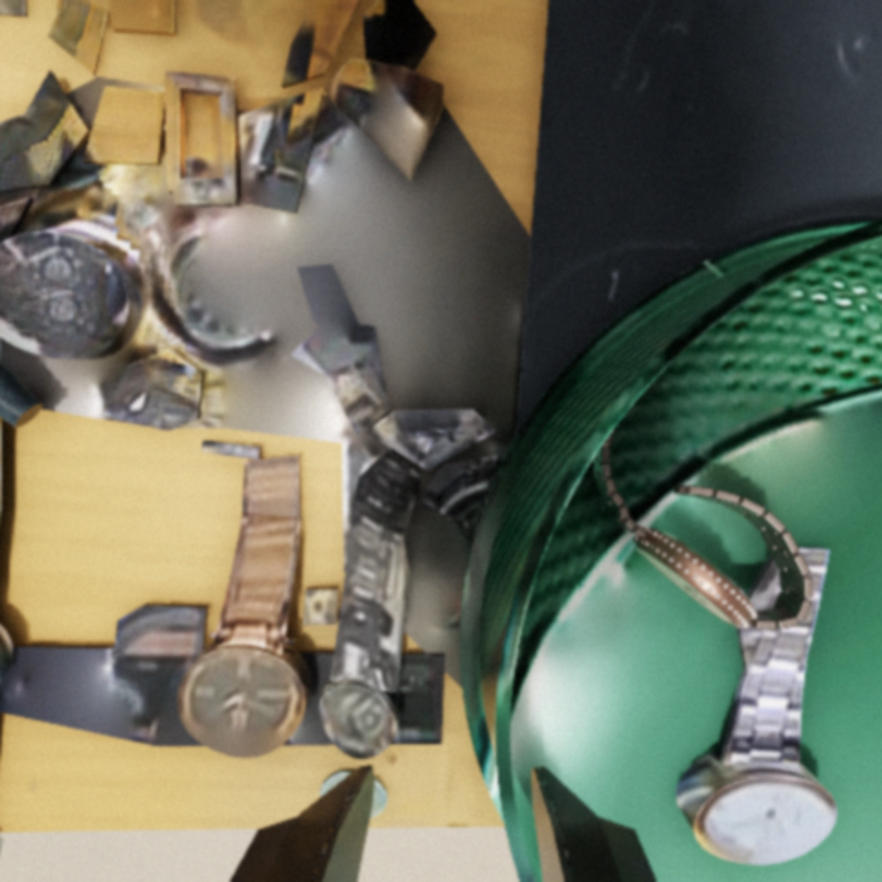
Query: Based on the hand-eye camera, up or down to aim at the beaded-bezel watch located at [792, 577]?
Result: up
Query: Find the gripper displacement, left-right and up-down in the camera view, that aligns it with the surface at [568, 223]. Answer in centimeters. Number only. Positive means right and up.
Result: [3.4, 13.7]
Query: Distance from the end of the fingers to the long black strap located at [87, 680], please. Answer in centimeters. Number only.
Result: 13.6
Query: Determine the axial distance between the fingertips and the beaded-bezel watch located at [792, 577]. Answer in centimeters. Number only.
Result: 5.6
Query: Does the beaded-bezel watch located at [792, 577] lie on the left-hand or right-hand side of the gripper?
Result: right
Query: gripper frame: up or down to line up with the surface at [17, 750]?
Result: down
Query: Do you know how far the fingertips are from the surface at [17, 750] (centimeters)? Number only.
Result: 16.1
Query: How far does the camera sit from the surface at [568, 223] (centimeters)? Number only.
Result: 20.2
